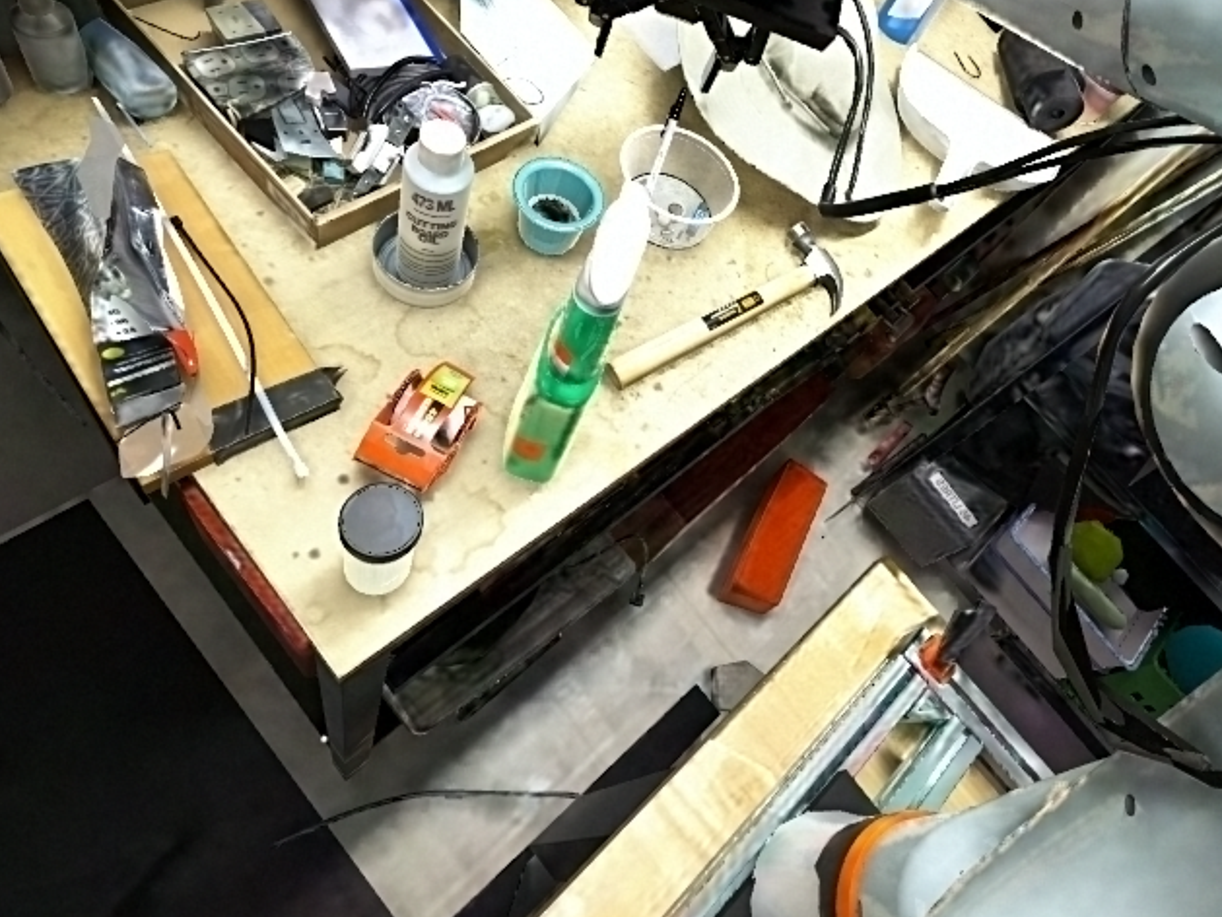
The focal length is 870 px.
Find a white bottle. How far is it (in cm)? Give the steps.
Pixel: (436, 253)
Opposite edges: (398, 213), (465, 219)
Span in pixels = sqrt((465 - 398)^2 + (219 - 213)^2) = 67 px
True span: about 5.1 cm
Depth = focal length * true span / span in pixels = 870 * 5.1 / 67 = 66.2 cm
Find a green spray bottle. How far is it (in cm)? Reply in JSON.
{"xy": [560, 356], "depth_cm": 59.0}
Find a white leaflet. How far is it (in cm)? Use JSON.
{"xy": [558, 57], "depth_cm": 92.1}
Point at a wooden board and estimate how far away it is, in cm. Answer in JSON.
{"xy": [276, 366], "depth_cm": 66.4}
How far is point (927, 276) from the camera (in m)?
1.236
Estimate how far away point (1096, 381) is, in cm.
30.6
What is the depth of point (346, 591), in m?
0.625
